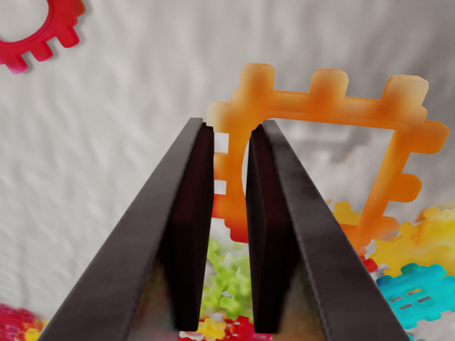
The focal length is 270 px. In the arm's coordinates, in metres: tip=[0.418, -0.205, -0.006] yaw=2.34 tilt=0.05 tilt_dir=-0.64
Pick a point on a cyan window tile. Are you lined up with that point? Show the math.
Cyan window tile: pixel (443, 302)
Spot straight below the gripper: (237, 111)
Error right in the image ≈ 0.127 m
Error up in the image ≈ -0.106 m
Image right, in the arm's axes = (cos(yaw), sin(yaw)) = (cos(2.34), sin(2.34)) = (-0.696, 0.718)
Image up, in the arm's axes = (-sin(yaw), cos(yaw)) = (-0.718, -0.696)
Move = error right × image right + error up × image up = 0.127 × (-0.696, 0.718) + (-0.106) × (-0.718, -0.696) = (-0.012, 0.165) m
New position = tip + move = (0.418, -0.205) + (-0.012, 0.165) = (0.406, -0.040) m
Length of the move = √((-0.012)² + 0.165²) = 0.165 m
Lined up (within 0.02 m)? 0.165 ≥ 0.02, so no
